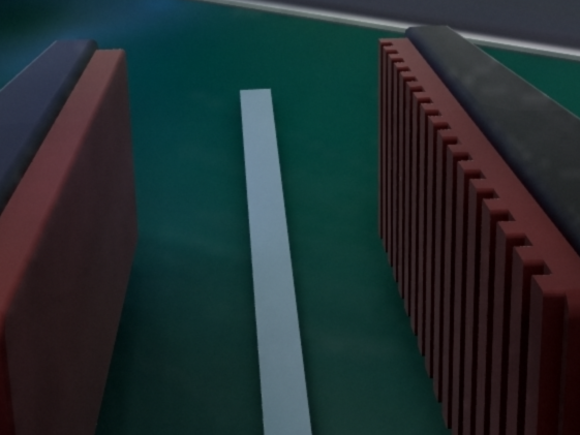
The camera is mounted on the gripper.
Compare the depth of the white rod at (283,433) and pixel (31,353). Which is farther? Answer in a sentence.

It would be the white rod at (283,433).

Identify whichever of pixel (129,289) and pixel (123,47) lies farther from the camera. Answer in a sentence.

Pixel (123,47) lies farther out.

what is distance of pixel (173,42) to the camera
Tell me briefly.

Roughly 18.5 cm from the viewpoint.

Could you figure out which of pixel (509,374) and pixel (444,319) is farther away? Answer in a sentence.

It's pixel (444,319).

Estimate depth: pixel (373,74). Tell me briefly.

Roughly 17.4 cm from the viewpoint.

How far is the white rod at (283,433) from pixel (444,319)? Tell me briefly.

~2.7 cm

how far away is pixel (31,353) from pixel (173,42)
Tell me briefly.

Somewhere around 12.7 cm.

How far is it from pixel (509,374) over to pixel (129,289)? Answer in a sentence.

It's about 7.1 cm.

